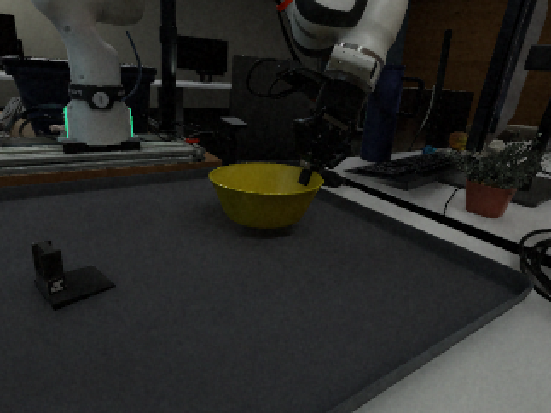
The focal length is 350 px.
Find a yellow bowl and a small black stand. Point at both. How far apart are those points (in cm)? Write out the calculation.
Yellow bowl: at (251, 197), depth ≈ 47.6 cm
Small black stand: at (67, 292), depth ≈ 36.6 cm
Offset across the image ≈ 20.6 cm
Depth offset = 47.6 - 36.6 = 11.0 cm
Total distance = √(offset across the image² + depth offset²) = √(20.6² + 11.0²) = 23.4 cm
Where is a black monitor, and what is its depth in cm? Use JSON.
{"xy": [502, 96], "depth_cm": 60.2}
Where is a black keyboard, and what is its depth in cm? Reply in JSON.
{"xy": [403, 178], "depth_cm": 79.6}
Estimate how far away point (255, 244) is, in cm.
51.1
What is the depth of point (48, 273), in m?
0.35
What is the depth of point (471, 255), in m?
0.48
